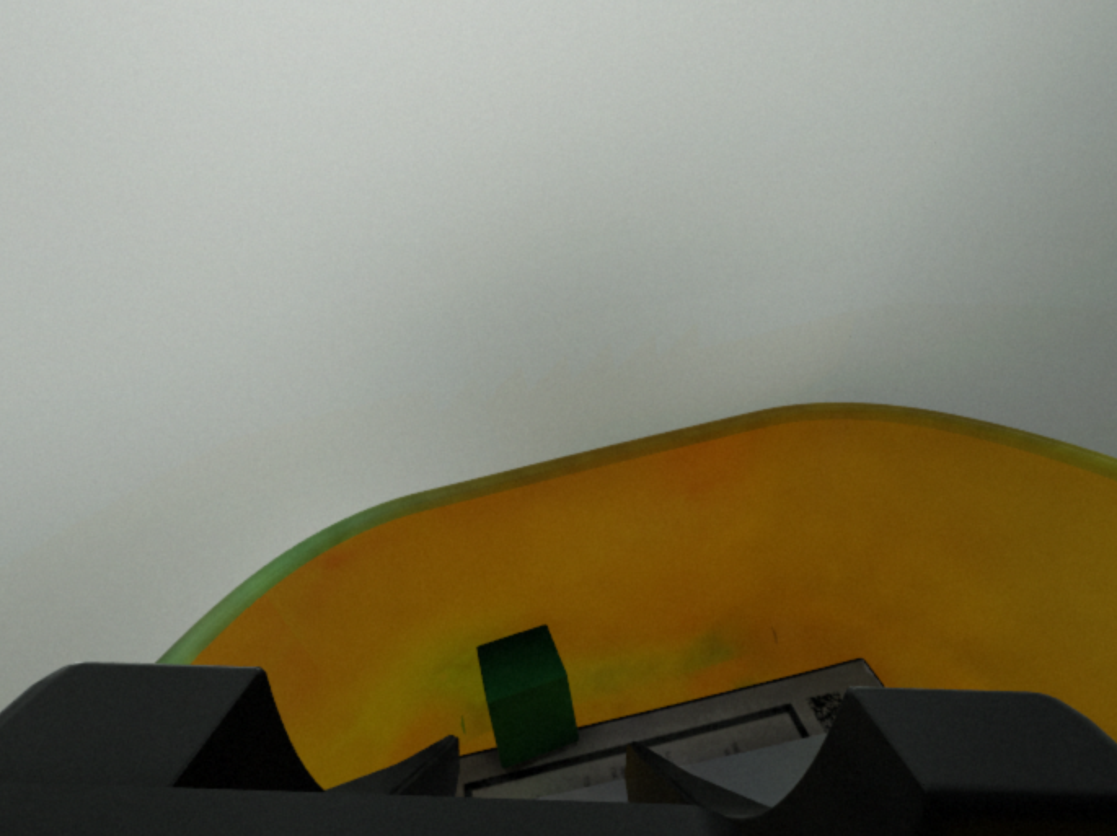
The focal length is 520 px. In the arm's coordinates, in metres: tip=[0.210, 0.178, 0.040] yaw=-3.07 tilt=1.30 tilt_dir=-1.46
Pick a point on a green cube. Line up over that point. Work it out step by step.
Green cube: at (516, 677)
Where the gripper would land: (560, 827)
Offset right in the picture ≈ -0.015 m
Offset up in the picture ≈ 0.039 m
Picture right, in the arm's axes = (cos(yaw), sin(yaw)) = (cos(-3.07), sin(-3.07)) = (-0.997, -0.072)
Picture up, in the arm's axes = (-sin(yaw), cos(yaw)) = (0.072, -0.997)
Move = offset right * picture right + offset up * picture up = -0.015 * (-0.997, -0.072) + 0.039 * (0.072, -0.997) = (0.018, -0.038) m
Target = tip + move = (0.210, 0.178) + (0.018, -0.038) = (0.228, 0.140) m
Distance to move = sqrt(0.018^2 + (-0.038)^2) = 0.042 m
Already lined up (within 0.02 m)? 0.042 >= 0.02, so no
